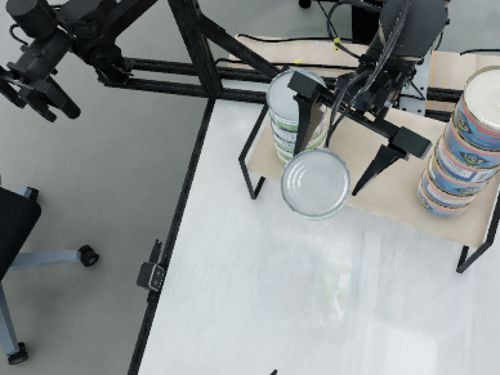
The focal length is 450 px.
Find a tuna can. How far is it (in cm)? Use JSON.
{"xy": [325, 191], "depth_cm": 54.3}
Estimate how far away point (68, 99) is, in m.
0.954
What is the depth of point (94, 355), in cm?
163.9
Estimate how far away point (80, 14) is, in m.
0.862
